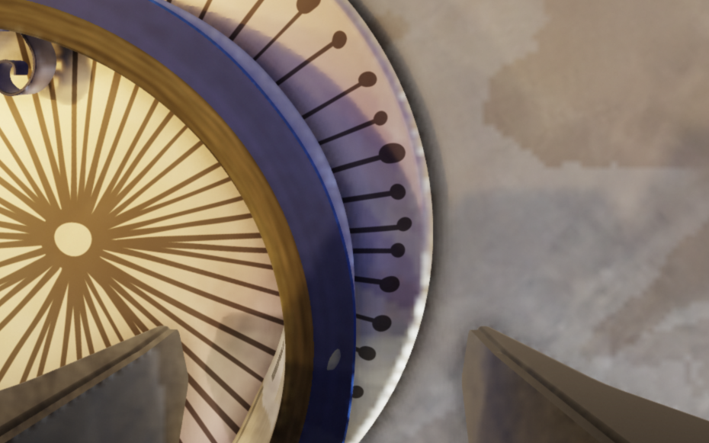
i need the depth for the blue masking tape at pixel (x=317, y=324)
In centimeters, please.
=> 10.3 cm.
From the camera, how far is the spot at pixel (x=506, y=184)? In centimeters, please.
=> 13.3 cm.
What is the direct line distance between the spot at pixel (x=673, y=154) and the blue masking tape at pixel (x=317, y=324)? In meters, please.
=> 0.065 m.
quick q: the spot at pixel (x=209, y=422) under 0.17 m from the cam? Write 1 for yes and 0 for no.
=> 1
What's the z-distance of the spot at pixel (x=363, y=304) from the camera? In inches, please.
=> 5.0 in.
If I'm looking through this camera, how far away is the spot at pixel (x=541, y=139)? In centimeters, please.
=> 13.2 cm.
